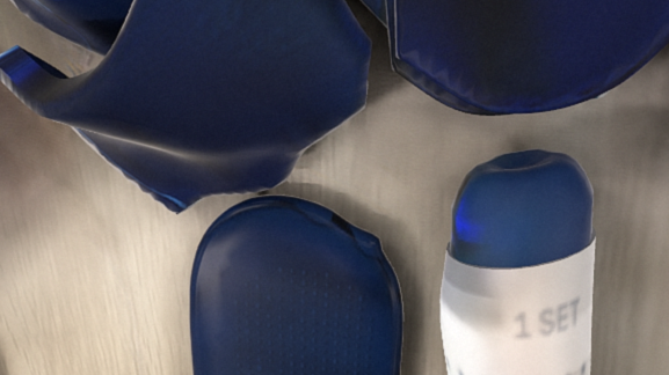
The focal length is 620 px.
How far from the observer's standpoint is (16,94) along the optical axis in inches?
7.29

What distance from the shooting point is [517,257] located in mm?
175

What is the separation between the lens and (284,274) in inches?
9.08

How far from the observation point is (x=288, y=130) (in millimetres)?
194

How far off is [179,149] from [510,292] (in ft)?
0.350

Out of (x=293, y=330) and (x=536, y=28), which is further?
(x=293, y=330)

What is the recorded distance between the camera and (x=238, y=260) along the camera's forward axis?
233mm

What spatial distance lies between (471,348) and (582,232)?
4.9 centimetres

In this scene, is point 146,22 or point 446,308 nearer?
point 146,22

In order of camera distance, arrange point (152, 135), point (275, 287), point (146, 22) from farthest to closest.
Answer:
point (275, 287)
point (152, 135)
point (146, 22)

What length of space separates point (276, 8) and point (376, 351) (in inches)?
5.08

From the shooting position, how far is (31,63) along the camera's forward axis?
0.192m

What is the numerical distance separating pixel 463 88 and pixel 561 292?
0.215ft

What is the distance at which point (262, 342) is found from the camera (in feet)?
0.792

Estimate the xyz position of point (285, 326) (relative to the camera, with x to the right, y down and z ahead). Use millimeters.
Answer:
(-19, 53, 237)

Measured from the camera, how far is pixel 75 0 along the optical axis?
20.0cm

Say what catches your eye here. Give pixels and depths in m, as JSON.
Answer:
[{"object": "dark blue cloth", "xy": [260, 80], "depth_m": 0.179}]

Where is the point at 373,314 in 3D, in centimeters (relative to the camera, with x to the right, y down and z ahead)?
(1.4, 4.6, 22.7)
